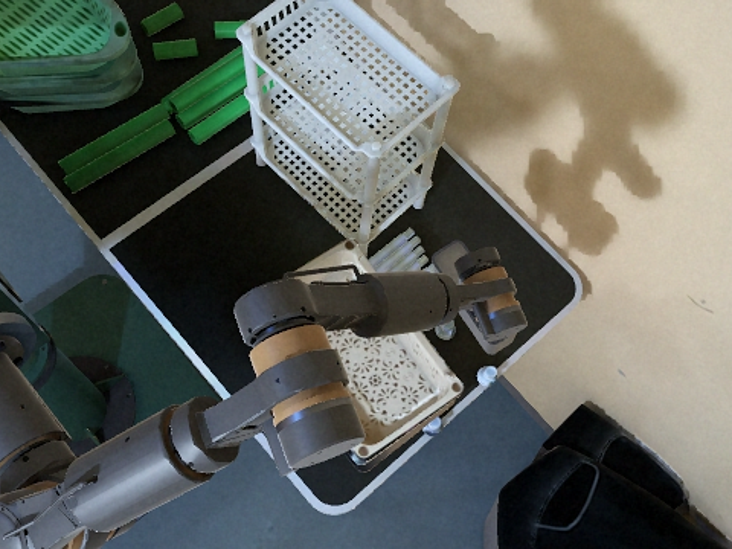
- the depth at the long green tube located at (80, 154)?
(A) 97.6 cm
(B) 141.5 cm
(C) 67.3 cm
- B
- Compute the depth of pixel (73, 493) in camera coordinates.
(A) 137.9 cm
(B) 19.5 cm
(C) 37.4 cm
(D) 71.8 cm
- D
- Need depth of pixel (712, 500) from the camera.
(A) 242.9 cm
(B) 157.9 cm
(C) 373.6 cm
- B
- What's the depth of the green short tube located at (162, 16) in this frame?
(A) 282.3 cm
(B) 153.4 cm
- B
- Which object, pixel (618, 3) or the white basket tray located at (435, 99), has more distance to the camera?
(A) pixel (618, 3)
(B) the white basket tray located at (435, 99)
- B
